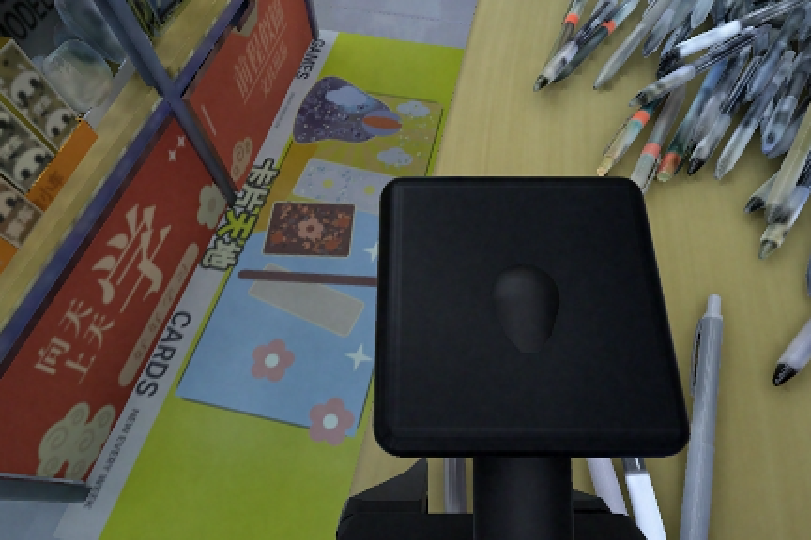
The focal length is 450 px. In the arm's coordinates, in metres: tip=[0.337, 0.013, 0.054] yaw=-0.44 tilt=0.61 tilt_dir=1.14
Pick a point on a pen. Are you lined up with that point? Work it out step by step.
Pen: pixel (751, 17)
Spot straight below the gripper: (448, 478)
Offset right in the image ~ 0.233 m
Offset up in the image ~ 0.310 m
Image right, in the arm's axes = (cos(yaw), sin(yaw)) = (cos(-0.44), sin(-0.44)) = (0.905, -0.426)
Image up, in the arm's axes = (-sin(yaw), cos(yaw)) = (0.426, 0.905)
Move = offset right * image right + offset up * image up = 0.233 * (0.905, -0.426) + 0.310 * (0.426, 0.905) = (0.343, 0.181) m
New position = tip + move = (0.337, 0.013) + (0.343, 0.181) = (0.680, 0.194) m
Length of the move = sqrt(0.343**2 + 0.181**2) = 0.388 m
Lined up (within 0.02 m)? 0.388 >= 0.02, so no
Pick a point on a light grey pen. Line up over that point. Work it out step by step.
Light grey pen: pixel (706, 420)
Spot straight below the gripper: (448, 478)
Offset right in the image ~ 0.127 m
Offset up in the image ~ 0.026 m
Image right, in the arm's axes = (cos(yaw), sin(yaw)) = (cos(-0.44), sin(-0.44)) = (0.905, -0.426)
Image up, in the arm's axes = (-sin(yaw), cos(yaw)) = (0.426, 0.905)
Move = offset right * image right + offset up * image up = 0.127 * (0.905, -0.426) + 0.026 * (0.426, 0.905) = (0.126, -0.031) m
New position = tip + move = (0.337, 0.013) + (0.126, -0.031) = (0.463, -0.018) m
Length of the move = sqrt(0.126**2 + (-0.031)**2) = 0.130 m
Lined up before the move (within 0.02 m)? 0.130 >= 0.02, so no
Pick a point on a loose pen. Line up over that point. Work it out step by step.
Loose pen: pixel (635, 122)
Spot straight below the gripper: (448, 478)
Offset right in the image ~ 0.139 m
Offset up in the image ~ 0.227 m
Image right, in the arm's axes = (cos(yaw), sin(yaw)) = (cos(-0.44), sin(-0.44)) = (0.905, -0.426)
Image up, in the arm's axes = (-sin(yaw), cos(yaw)) = (0.426, 0.905)
Move = offset right * image right + offset up * image up = 0.139 * (0.905, -0.426) + 0.227 * (0.426, 0.905) = (0.222, 0.146) m
New position = tip + move = (0.337, 0.013) + (0.222, 0.146) = (0.559, 0.159) m
Length of the move = sqrt(0.222**2 + 0.146**2) = 0.266 m
Lined up before the move (within 0.02 m)? 0.266 >= 0.02, so no
